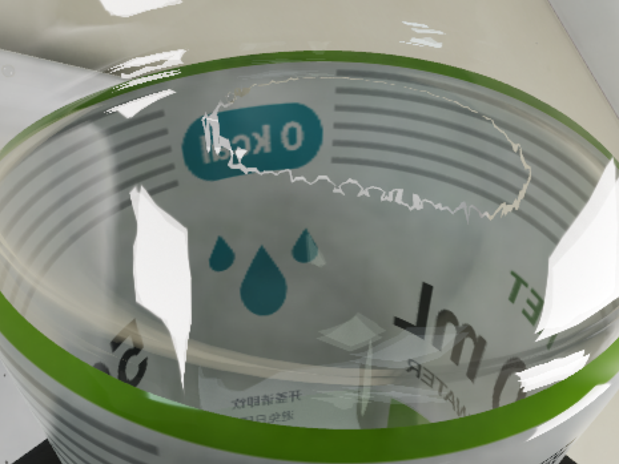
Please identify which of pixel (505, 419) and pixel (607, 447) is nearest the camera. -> pixel (505, 419)
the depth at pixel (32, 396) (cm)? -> 5.3
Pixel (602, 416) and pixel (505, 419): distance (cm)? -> 43.0
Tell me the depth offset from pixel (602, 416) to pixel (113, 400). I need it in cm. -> -37.7
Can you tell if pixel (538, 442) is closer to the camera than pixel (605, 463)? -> Yes.
